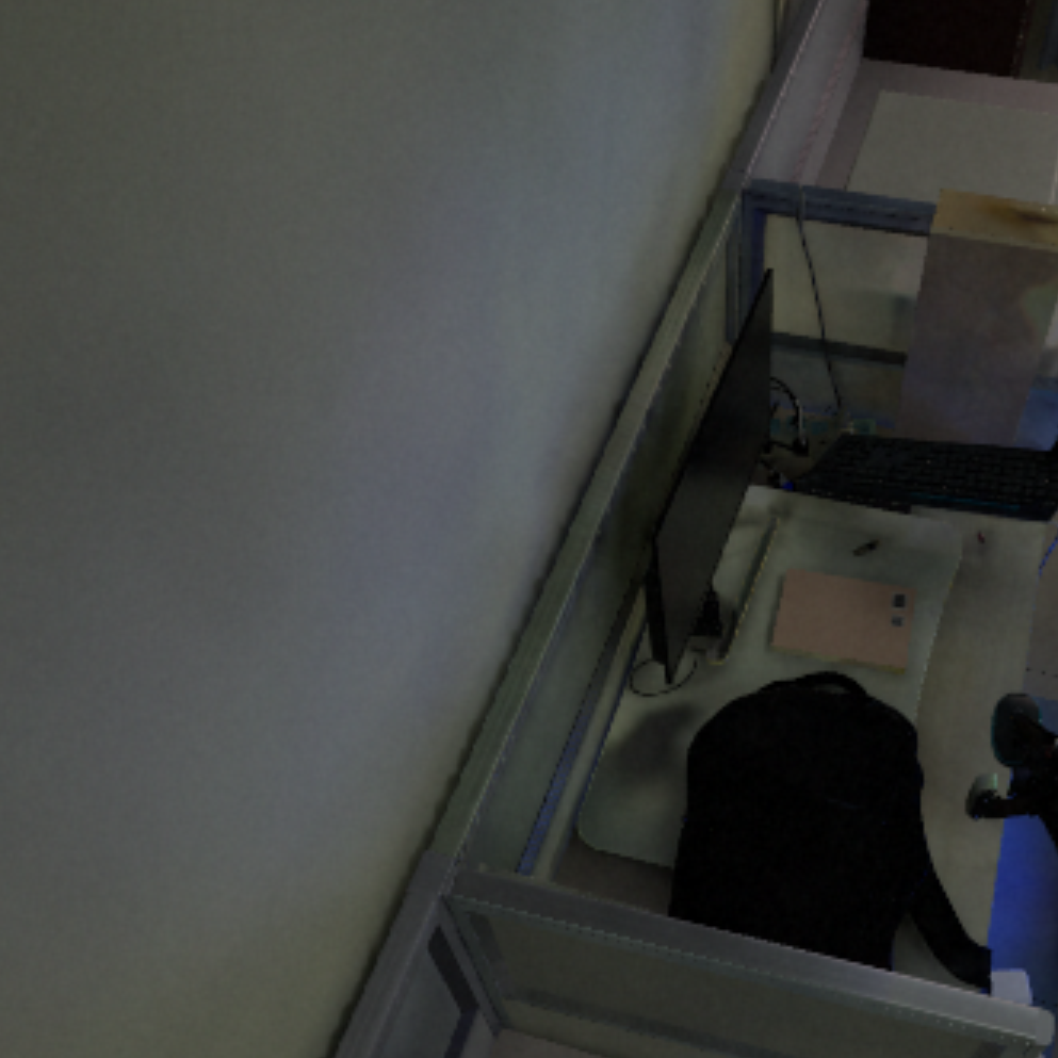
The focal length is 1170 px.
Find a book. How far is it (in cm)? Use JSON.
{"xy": [816, 628], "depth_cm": 183.8}
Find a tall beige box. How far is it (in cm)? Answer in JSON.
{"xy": [1008, 292], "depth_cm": 174.3}
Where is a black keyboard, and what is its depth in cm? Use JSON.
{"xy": [1011, 471], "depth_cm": 175.9}
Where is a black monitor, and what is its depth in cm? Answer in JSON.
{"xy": [688, 506], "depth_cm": 155.6}
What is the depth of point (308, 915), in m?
1.029
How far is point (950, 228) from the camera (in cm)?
170.3
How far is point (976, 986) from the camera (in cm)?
156.5
